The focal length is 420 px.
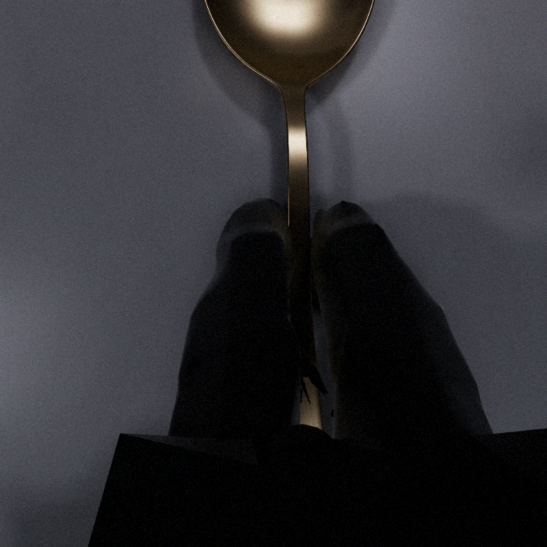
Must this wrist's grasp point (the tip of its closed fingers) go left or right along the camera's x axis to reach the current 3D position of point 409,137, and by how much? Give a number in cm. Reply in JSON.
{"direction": "right", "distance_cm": 3.1}

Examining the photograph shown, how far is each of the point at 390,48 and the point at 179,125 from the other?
6.1 cm

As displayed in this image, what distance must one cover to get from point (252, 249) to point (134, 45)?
7.9 cm

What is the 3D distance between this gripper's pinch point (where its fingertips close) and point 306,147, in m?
0.019

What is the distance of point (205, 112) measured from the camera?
0.114 meters

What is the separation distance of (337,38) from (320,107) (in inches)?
0.67

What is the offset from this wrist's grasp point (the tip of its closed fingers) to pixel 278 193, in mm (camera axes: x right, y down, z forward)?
(-4, -9, 8)

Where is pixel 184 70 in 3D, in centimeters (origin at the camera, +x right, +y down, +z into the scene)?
(-2.4, -5.5, 11.4)

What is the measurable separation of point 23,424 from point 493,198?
143mm

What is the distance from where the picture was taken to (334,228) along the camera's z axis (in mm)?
78

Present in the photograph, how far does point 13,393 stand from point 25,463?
0.065 ft

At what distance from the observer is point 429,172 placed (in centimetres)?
11.5

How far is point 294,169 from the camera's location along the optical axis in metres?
0.098

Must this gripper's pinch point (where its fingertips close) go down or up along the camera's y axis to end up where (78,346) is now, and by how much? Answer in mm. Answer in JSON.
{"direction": "down", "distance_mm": 33}

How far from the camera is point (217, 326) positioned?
6.0 cm

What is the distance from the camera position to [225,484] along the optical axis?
0.026 m

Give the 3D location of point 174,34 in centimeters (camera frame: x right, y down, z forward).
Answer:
(-2.7, -6.5, 11.4)

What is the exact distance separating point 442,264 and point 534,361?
0.037 m

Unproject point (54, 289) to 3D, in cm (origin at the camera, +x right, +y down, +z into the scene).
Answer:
(-6.0, 0.4, 11.5)

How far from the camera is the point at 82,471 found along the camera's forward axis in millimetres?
117

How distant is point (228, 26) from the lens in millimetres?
104

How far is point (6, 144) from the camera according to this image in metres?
0.114
